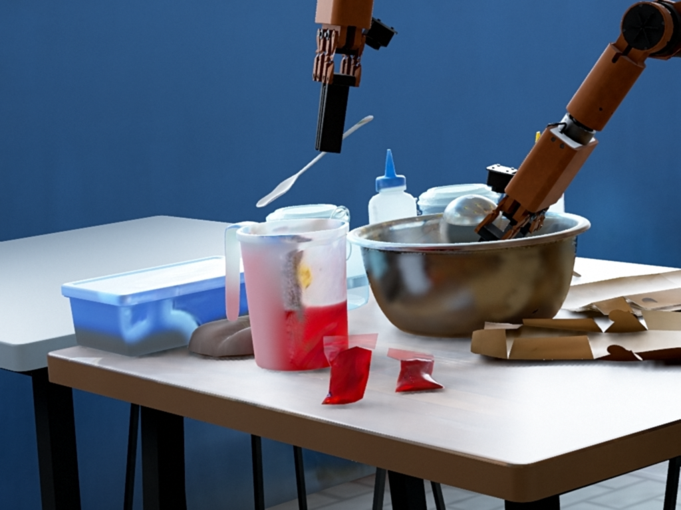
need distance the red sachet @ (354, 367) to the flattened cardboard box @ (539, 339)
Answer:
22 centimetres.
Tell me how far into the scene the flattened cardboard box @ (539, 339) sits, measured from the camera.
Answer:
187 centimetres.
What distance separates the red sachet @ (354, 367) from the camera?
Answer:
175 centimetres.
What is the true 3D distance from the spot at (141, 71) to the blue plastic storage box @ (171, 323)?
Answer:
141 centimetres.
